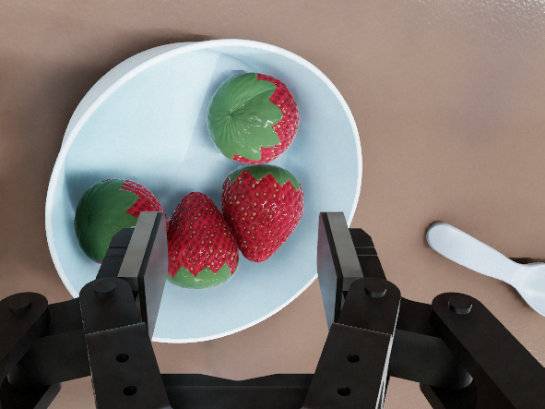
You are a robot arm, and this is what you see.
The light blue spoon at (483,261) lies at roughly 343 mm from the camera.
Measured from the fingertips in the gripper frame, the spot at (317,14) lies 31 mm right, 48 mm up and 105 mm forward.
The range from the camera to the red strawberry at (255,201) is 245 mm.
Measured at the fingertips, my distance to the spot at (447,172) is 179 mm.
Relative to the end effector, the light blue spoon at (483,261) falls on the right.
The estimated depth of the spot at (385,162) from the camera is 310 mm.
For the jaws to point directly at the light blue spoon at (483,261), the camera frame direction is down.
Taken left-right from the claw, the red strawberry at (255,201) is located 5 mm right.
